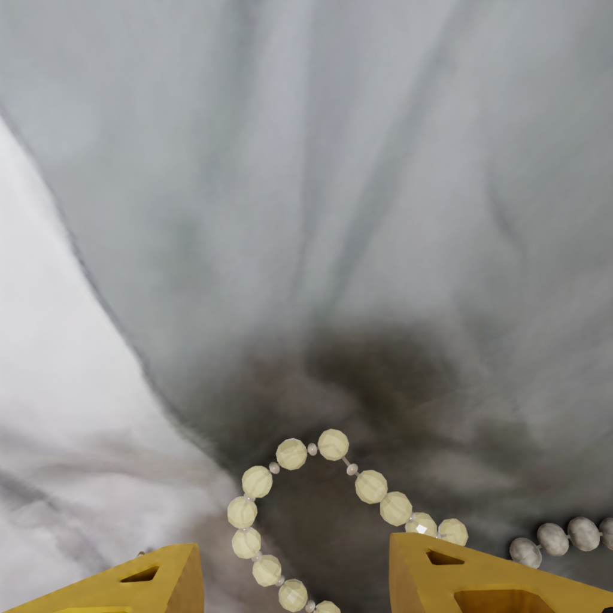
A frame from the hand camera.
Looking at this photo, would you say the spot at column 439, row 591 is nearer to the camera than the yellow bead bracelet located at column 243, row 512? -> Yes.
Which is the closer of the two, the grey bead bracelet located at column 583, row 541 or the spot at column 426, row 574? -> Looks like the spot at column 426, row 574.
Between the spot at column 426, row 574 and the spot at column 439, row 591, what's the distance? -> The distance is about 5 mm.
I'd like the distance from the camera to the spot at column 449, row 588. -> 65 mm from the camera.
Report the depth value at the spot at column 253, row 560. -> Approximately 135 mm.
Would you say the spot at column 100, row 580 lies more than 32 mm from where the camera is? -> Yes.
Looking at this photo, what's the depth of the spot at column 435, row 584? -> About 66 mm from the camera.
